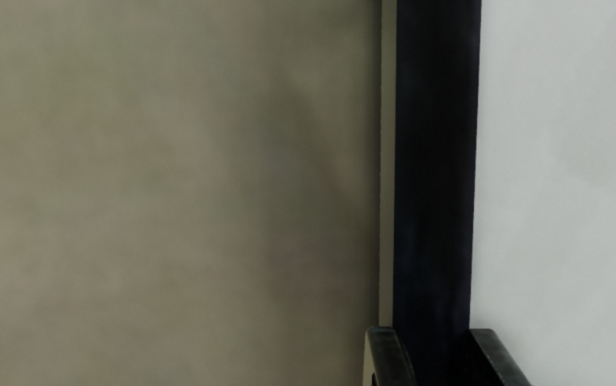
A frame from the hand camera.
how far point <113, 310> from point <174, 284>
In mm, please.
18 mm

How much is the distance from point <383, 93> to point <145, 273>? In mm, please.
79 mm

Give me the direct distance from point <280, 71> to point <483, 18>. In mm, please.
53 mm

